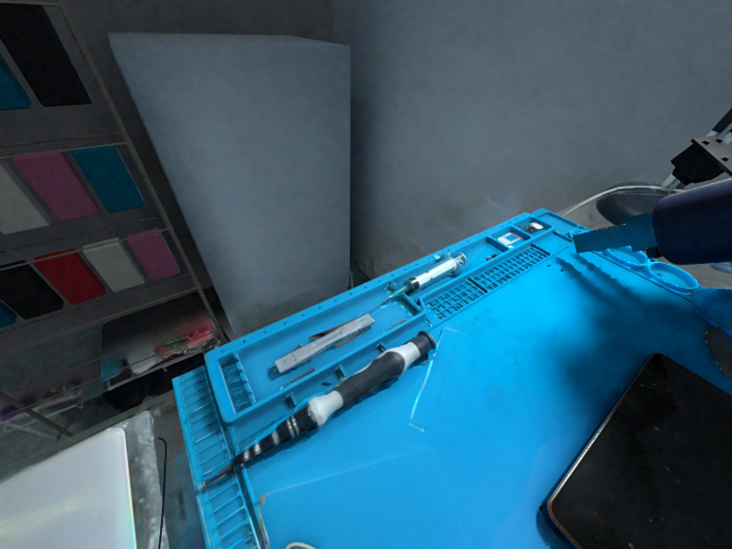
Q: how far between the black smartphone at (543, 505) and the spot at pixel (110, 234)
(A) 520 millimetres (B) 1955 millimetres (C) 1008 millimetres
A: B
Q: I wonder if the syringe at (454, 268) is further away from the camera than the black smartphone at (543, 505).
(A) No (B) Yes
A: B
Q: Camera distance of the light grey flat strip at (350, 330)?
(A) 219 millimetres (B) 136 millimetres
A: A
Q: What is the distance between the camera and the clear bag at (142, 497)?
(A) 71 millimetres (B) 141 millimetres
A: B
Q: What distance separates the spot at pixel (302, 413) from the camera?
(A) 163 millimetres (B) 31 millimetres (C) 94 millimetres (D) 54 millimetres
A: A
